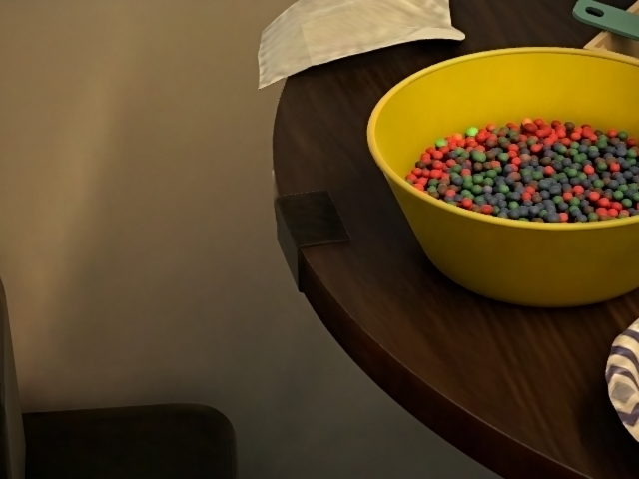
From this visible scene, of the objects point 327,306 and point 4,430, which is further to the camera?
point 4,430

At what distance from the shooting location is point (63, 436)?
201.0 centimetres

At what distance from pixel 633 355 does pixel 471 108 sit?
219mm

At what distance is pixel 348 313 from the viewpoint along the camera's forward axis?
3.263ft

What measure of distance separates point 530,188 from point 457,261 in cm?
6.6

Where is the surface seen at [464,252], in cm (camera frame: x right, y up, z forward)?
(6.7, -0.6, 97.2)

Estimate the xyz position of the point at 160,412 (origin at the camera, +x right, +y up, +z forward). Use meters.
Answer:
(-0.155, -0.168, 2.037)

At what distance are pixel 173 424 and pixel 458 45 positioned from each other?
0.872 metres

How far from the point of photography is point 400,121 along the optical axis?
3.429 ft

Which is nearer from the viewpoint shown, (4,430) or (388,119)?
(388,119)

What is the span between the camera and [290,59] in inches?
47.66

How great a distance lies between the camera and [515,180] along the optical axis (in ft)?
3.396

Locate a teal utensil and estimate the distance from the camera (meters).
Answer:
(609, 21), 1.106 meters

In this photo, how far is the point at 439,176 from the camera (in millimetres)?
1037

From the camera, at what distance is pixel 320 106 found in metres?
1.169

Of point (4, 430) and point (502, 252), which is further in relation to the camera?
point (4, 430)

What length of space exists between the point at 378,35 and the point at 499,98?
0.543 ft

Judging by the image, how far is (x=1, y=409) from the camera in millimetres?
1734
